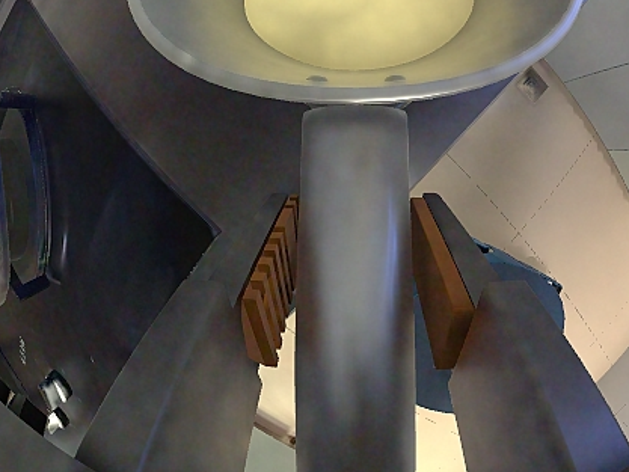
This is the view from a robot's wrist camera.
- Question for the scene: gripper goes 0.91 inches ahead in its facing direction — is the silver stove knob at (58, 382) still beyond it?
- No.
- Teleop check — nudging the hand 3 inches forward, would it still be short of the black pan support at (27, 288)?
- No.
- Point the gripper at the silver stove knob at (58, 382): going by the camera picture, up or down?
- The gripper should go down.
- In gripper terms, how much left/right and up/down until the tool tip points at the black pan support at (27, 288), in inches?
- It needs 10.8 inches left and 2.9 inches down.
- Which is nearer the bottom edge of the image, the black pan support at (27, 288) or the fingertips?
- The black pan support at (27, 288) is nearer the bottom of the image than the fingertips.
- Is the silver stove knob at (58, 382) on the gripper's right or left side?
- Left, that's it.
